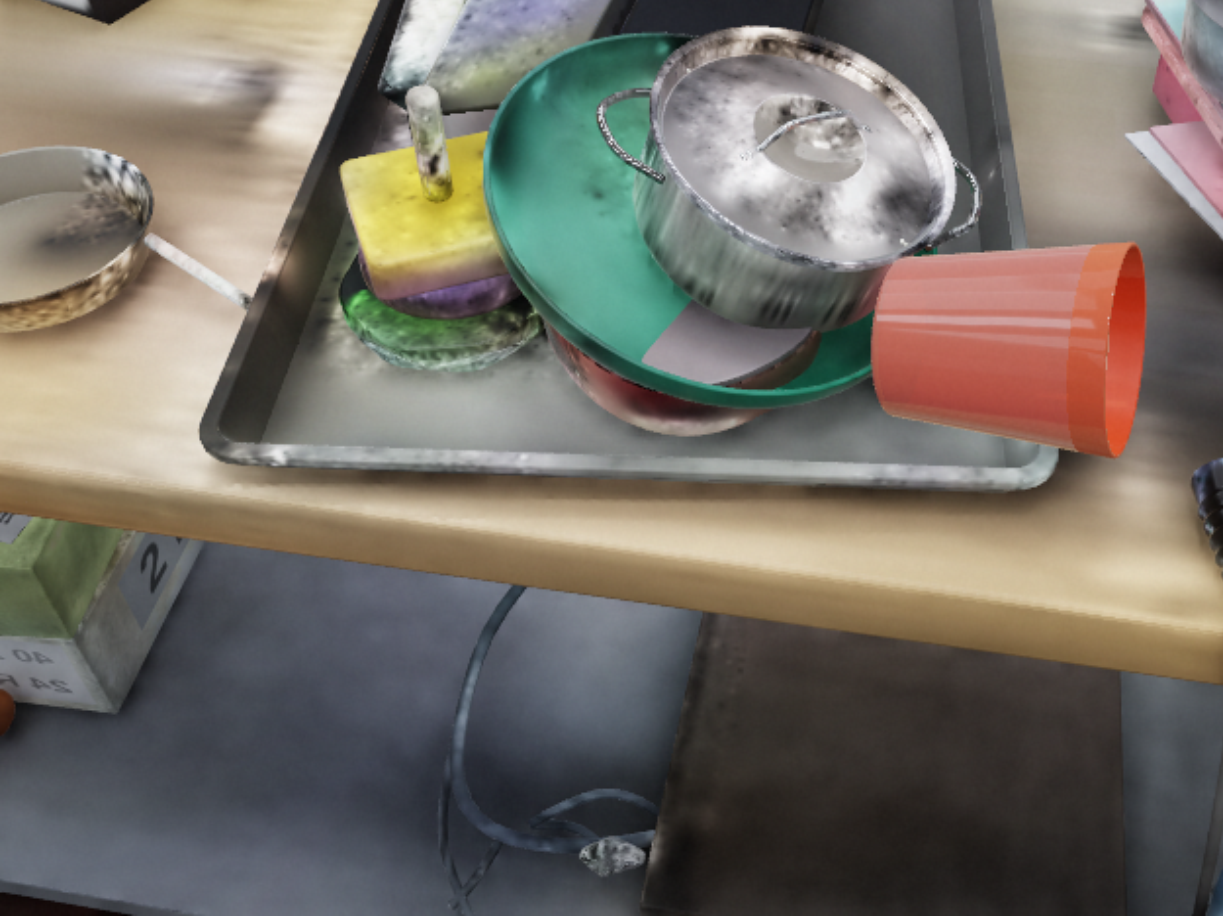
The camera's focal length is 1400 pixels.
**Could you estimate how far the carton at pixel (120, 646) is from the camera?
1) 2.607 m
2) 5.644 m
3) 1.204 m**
3

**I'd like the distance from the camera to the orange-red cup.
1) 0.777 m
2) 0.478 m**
2

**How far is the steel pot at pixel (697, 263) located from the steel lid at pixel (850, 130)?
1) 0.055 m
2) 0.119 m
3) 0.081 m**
3

